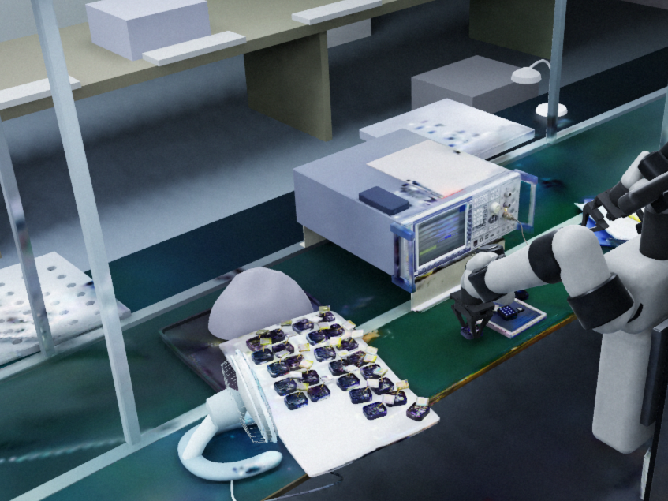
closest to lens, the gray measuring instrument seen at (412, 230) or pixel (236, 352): pixel (236, 352)
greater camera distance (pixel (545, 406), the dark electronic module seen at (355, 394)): pixel (545, 406)
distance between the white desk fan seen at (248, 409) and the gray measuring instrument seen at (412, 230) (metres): 0.7
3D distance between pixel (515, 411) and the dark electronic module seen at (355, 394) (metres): 1.3
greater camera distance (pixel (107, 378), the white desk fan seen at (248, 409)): pixel (107, 378)
